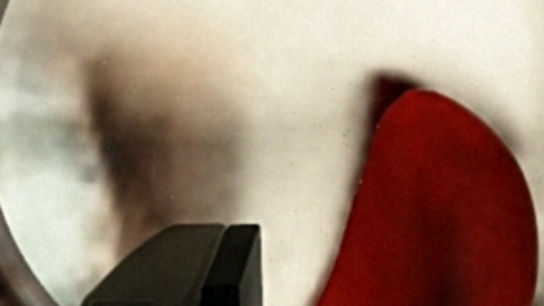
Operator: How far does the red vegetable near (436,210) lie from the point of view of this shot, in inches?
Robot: approximately 7.4in
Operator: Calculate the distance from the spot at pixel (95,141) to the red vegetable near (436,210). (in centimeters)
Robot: approximately 4.9cm
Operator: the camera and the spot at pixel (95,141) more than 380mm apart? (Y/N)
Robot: N
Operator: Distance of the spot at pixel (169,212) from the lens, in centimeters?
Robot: approximately 20.2cm
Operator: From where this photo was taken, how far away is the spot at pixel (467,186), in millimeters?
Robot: approximately 186mm
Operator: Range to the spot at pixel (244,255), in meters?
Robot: approximately 0.167m
